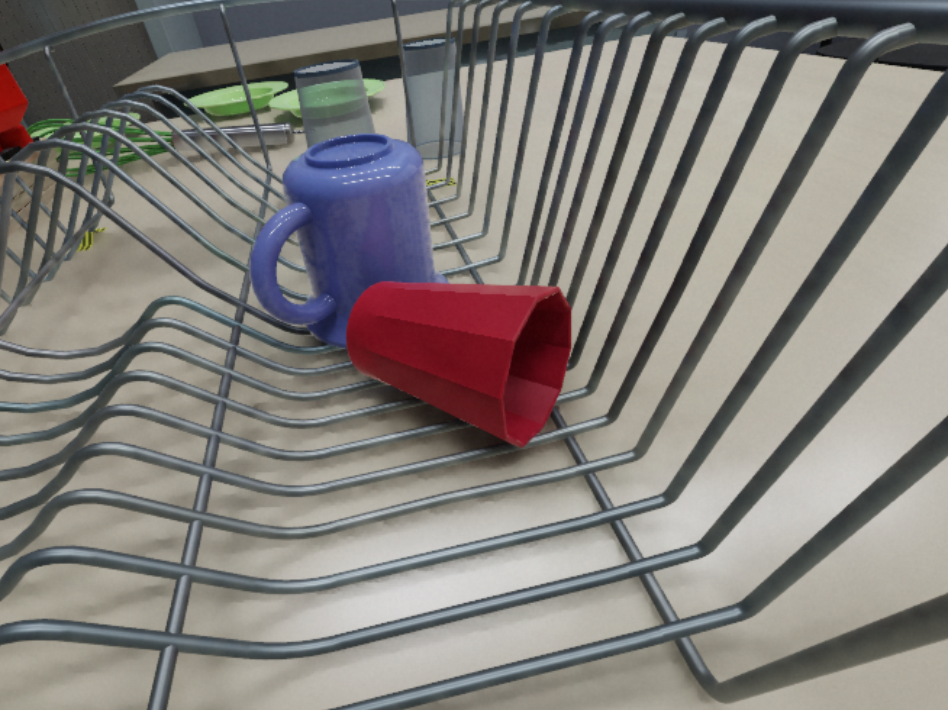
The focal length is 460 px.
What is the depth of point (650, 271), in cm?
19.1
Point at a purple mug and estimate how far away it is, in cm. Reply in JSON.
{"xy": [377, 203], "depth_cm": 13.9}
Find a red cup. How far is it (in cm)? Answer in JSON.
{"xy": [474, 376], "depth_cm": 10.6}
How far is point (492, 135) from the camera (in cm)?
36.4
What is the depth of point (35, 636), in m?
0.07
